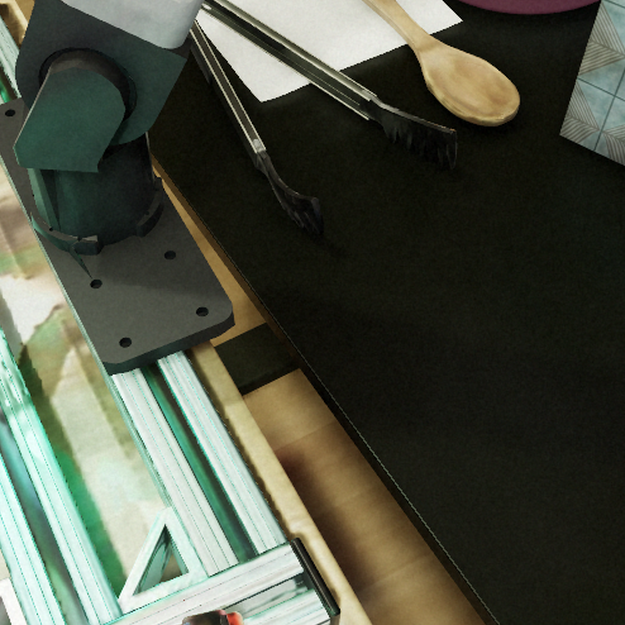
- Looking at this photo, would you say the surface at x=30, y=471 is nearer to the camera than the surface at x=461, y=451?
- yes
- Looking at this photo, would you say the wooden spoon at pixel x=486, y=105 is nearer to the camera than the surface at x=91, y=372?
- no
- Looking at this photo, would you say the surface at x=368, y=488 is nearer to the camera than the surface at x=566, y=397?
- no
